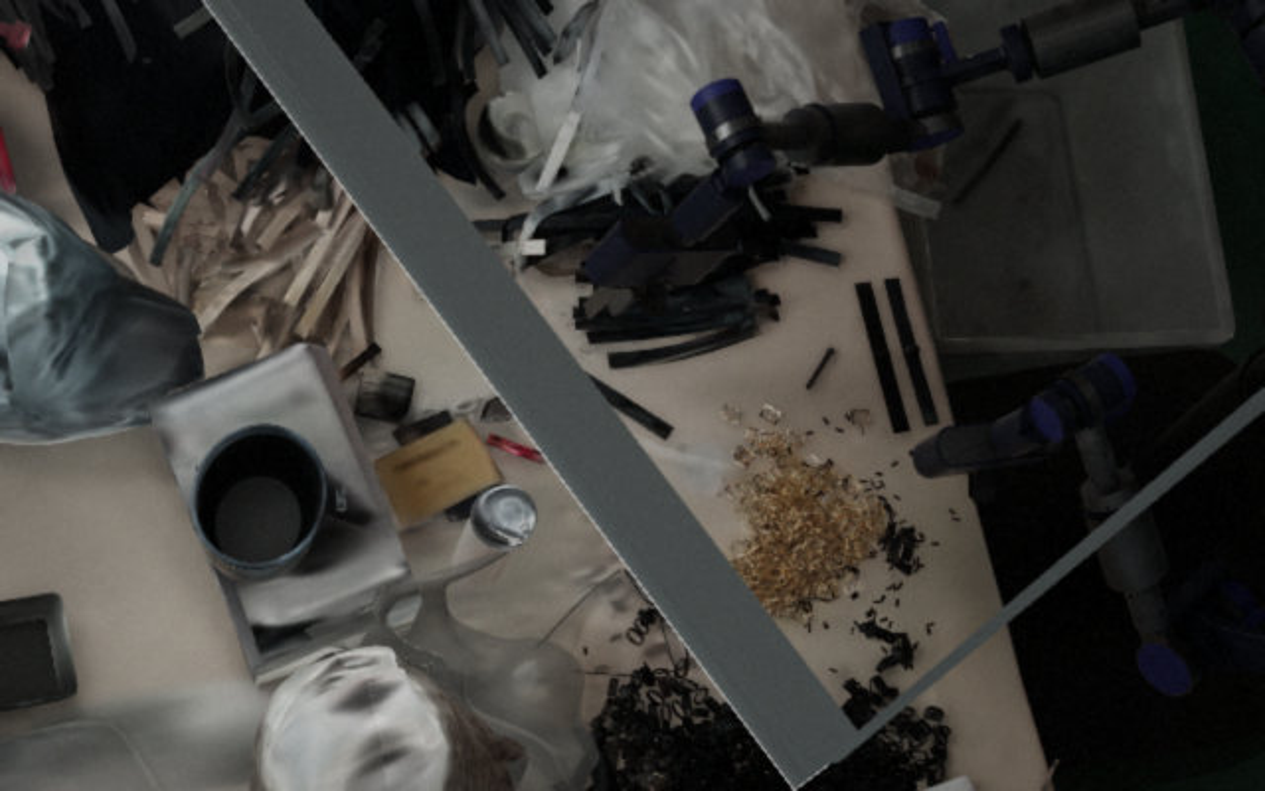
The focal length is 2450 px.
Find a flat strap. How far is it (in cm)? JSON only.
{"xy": [619, 406], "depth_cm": 297.0}
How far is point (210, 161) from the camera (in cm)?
284.3
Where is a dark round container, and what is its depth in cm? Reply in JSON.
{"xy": [259, 479], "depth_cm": 270.8}
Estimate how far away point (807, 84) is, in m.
3.126
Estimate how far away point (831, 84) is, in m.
3.164
